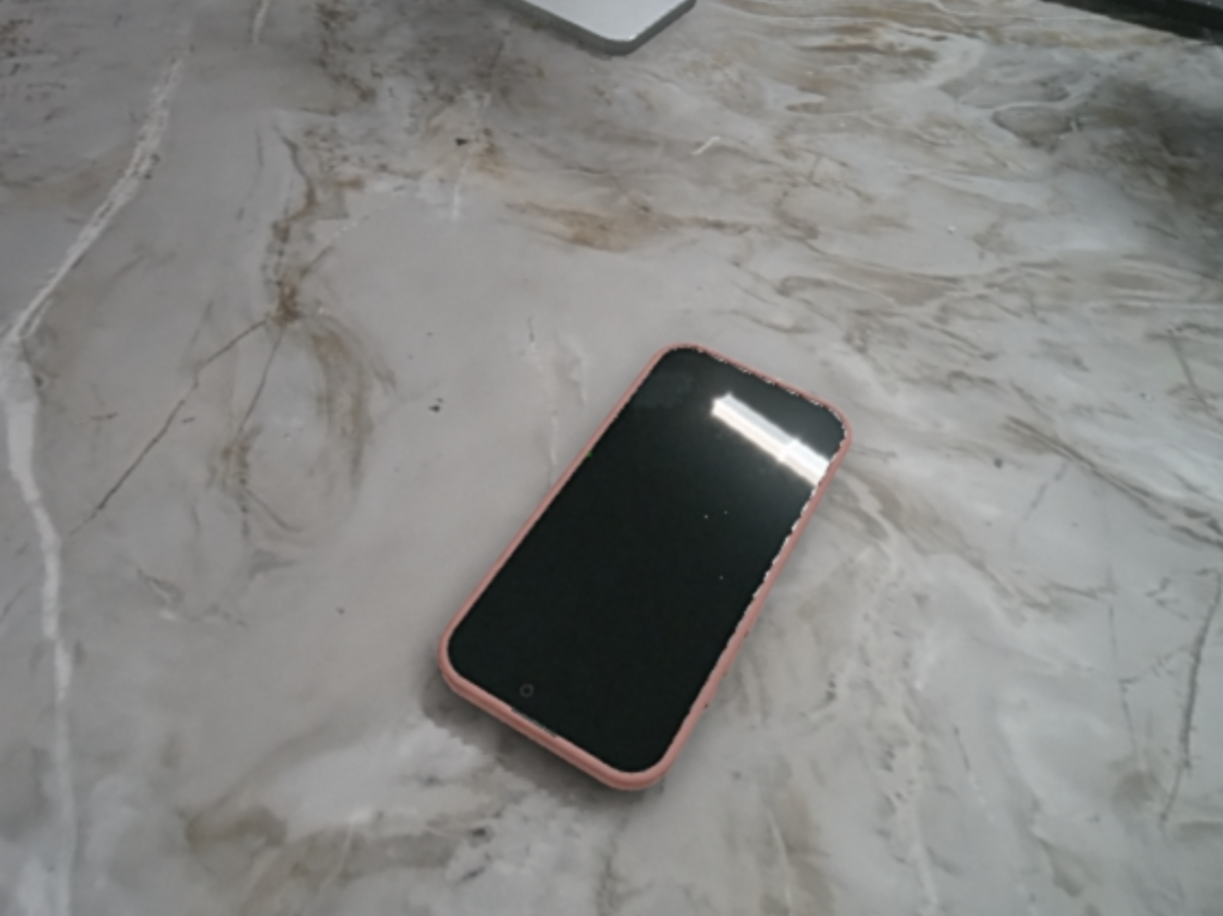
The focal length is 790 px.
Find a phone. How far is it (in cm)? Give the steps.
Location: (638, 584)
Edges: (555, 493), (750, 606)
Apparent span = √((750 − 555)² + (606 − 493)²) = 225 px
Actual span ≈ 7.0 cm
Depth = focal length × actual span ÷ apparent span = 790 × 7.0 ÷ 225 = 24.6 cm
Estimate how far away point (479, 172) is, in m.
0.338
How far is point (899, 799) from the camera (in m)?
0.218
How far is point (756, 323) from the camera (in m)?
0.300
